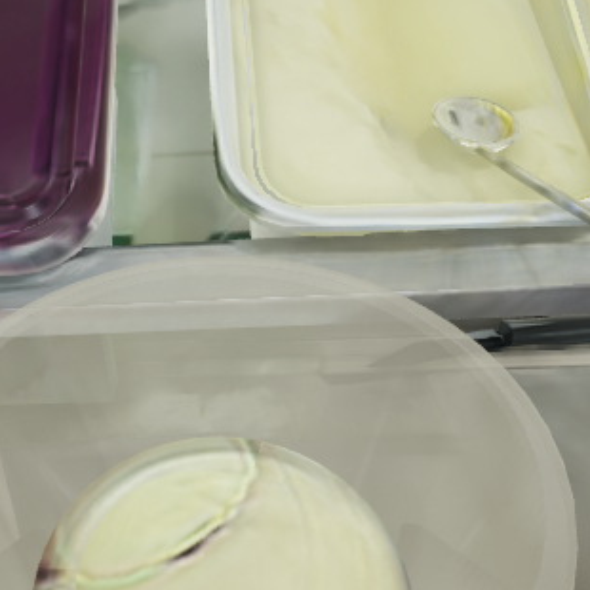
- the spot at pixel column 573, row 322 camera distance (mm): 461
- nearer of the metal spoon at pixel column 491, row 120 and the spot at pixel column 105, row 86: spot at pixel column 105, row 86
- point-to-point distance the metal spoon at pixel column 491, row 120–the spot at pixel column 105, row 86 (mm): 128
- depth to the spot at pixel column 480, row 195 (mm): 205
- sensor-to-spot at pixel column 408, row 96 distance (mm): 235
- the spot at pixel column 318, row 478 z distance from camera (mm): 111
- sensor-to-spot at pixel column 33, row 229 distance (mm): 153
